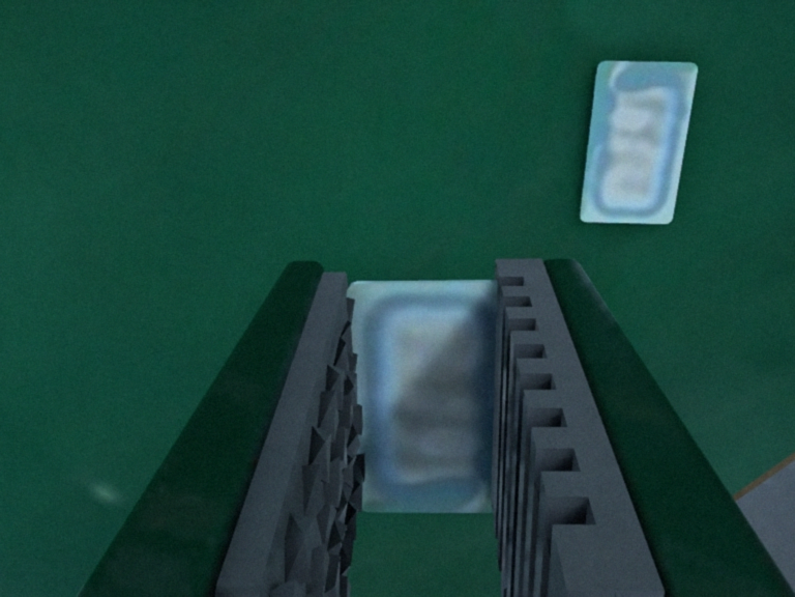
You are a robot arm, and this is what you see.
axial distance tip to the label sticker near (644, 160) (cm) = 5.4
wrist cam up-down from the gripper axis to the label sticker near (644, 160) (cm) = up by 0.8
the label sticker near (644, 160) horizontal offset from tool tip (cm) = right by 3.3
